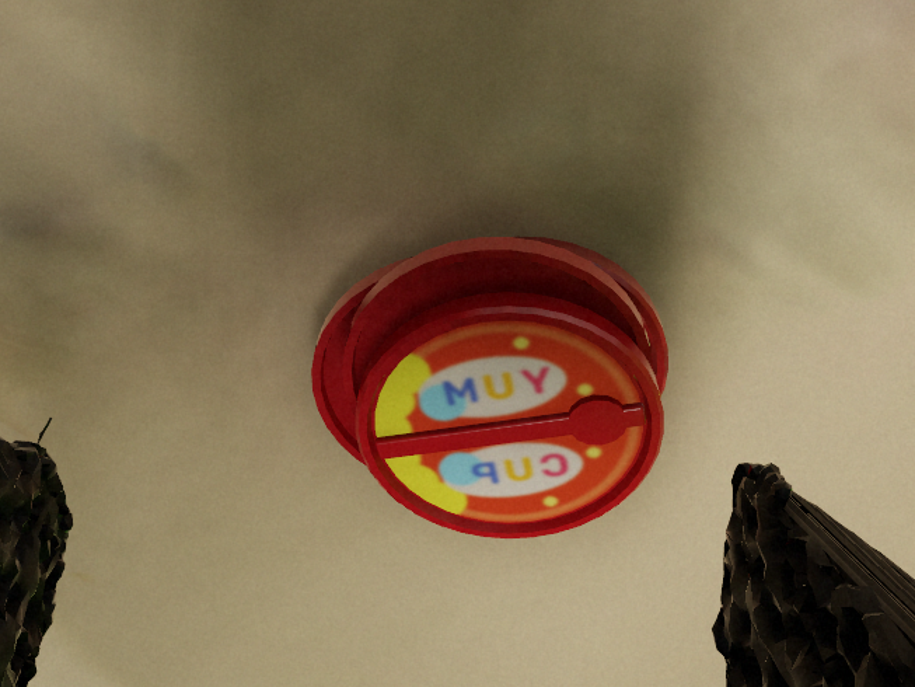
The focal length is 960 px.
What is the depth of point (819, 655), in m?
0.077
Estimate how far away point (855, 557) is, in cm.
7.7
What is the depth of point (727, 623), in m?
0.096
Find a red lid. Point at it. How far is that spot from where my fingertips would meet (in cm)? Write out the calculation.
Where the fingertips would meet: at (390, 504), depth ~ 9.9 cm
Red lid: at (474, 450), depth ~ 16.0 cm
Forward = object depth - fingertip depth = 16.0 - 9.9 = 6.1 cm
Right of the fingertips ~ 1.1 cm
Down from the fingertips ~ 0.7 cm
Straight-line distance = sqrt(forward**2 + right**2 + down**2) = sqrt(6.1**2 + 1.1**2 + 0.7**2) = 6.2 cm
